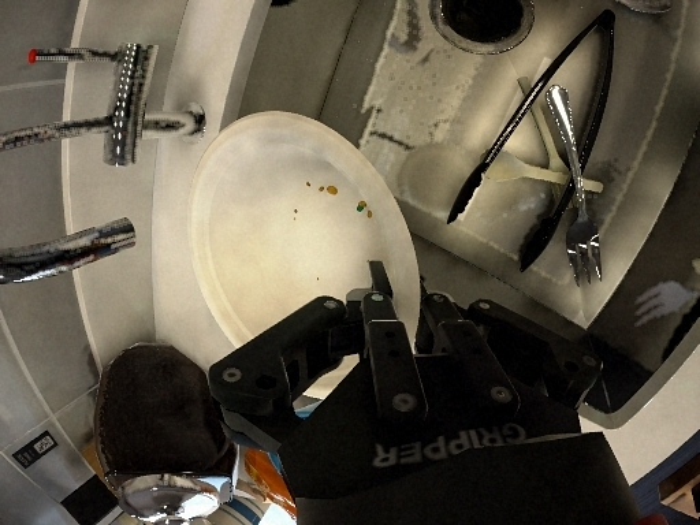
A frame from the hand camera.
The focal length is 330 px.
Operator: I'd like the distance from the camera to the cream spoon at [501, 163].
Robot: 31.3 cm
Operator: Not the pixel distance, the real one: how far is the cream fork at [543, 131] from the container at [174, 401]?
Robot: 50.7 cm
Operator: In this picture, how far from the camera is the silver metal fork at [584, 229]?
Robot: 29.0 cm
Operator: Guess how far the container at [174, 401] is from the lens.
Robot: 32.8 cm
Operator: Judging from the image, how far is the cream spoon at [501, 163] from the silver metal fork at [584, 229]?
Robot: 11.7 cm
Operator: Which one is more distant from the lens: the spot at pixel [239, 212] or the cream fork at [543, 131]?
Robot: The cream fork at [543, 131]
